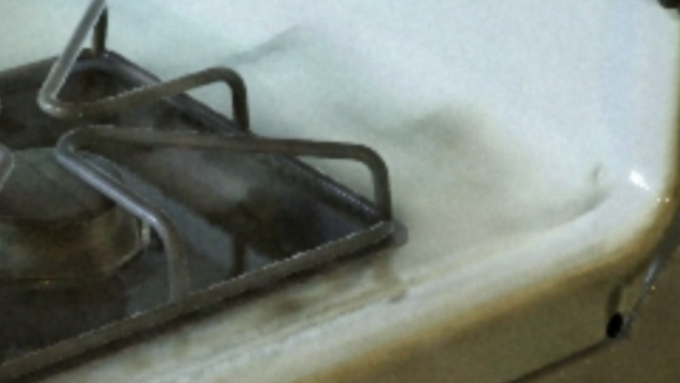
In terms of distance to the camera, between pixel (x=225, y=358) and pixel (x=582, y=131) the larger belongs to pixel (x=582, y=131).
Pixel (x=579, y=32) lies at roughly 82.5cm from the camera.
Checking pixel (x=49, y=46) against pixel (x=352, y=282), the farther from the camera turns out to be pixel (x=49, y=46).
